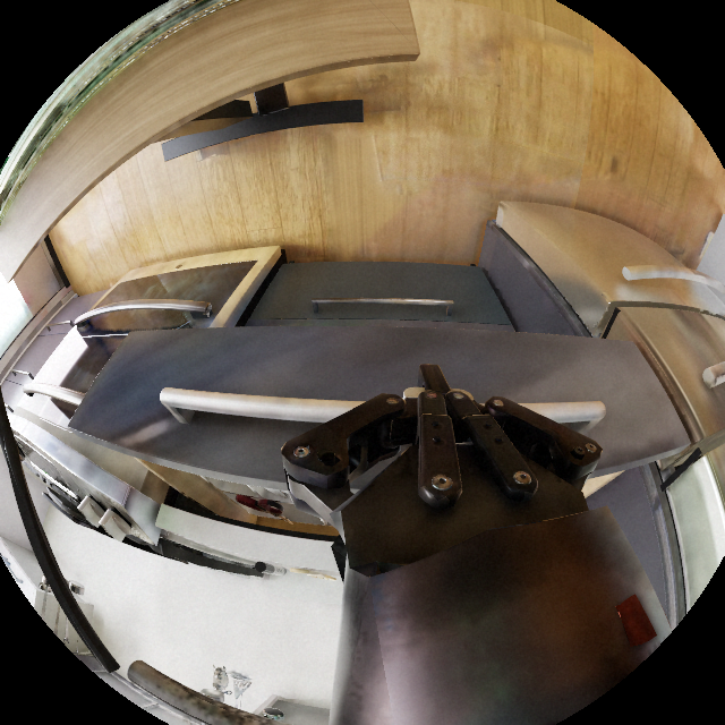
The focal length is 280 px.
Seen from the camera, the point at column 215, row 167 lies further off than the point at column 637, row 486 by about 473 millimeters.
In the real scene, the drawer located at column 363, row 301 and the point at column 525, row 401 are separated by 491 millimeters, point to point.
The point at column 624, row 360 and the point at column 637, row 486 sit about 172 millimeters from each other.
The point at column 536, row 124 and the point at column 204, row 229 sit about 1182 millimeters from each other.
